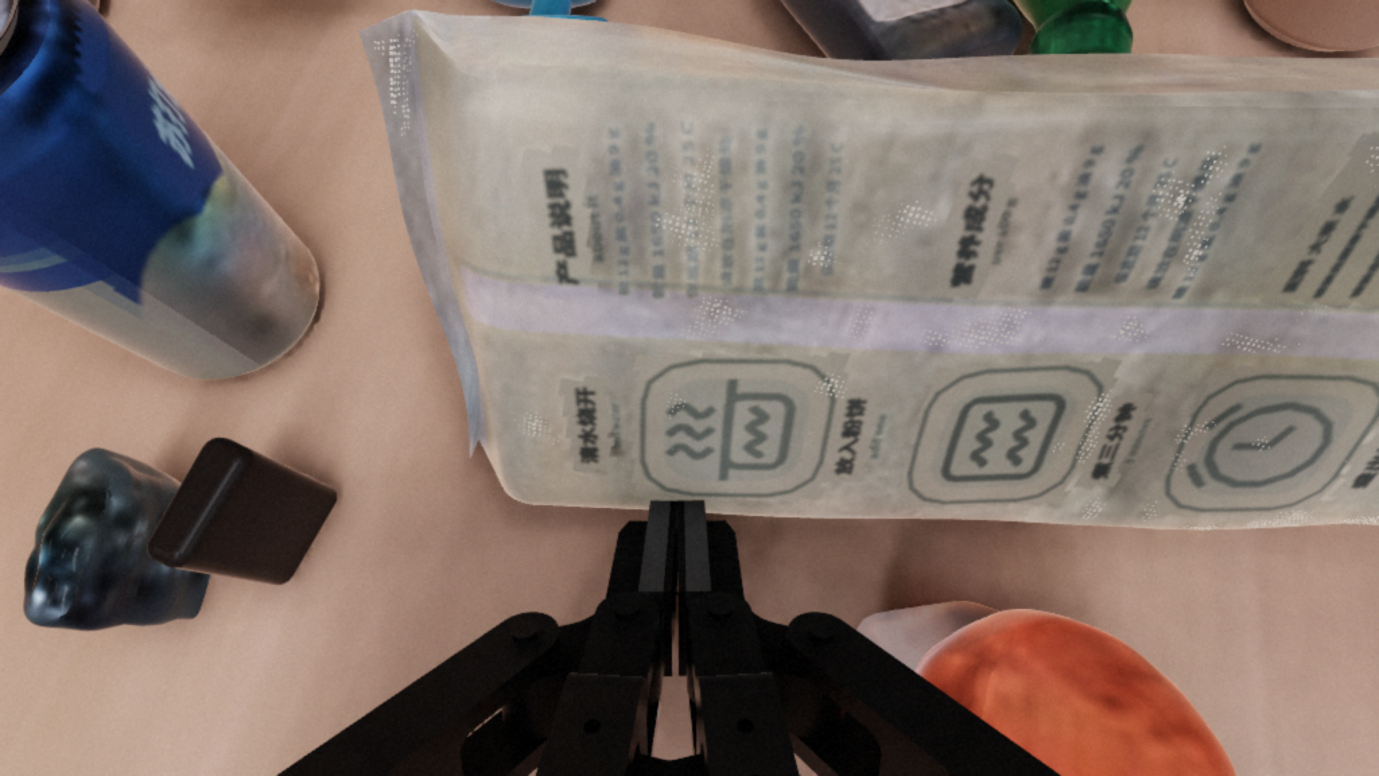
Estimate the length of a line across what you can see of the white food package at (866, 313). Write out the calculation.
Real size ≈ 11.0 cm
Edge pixels: (856, 518), (879, 60)
Size in the image = √((879 − 856)² + (518 − 60)²) = 459 px
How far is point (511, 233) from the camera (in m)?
0.131
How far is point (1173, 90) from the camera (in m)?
0.143
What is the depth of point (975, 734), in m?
0.103
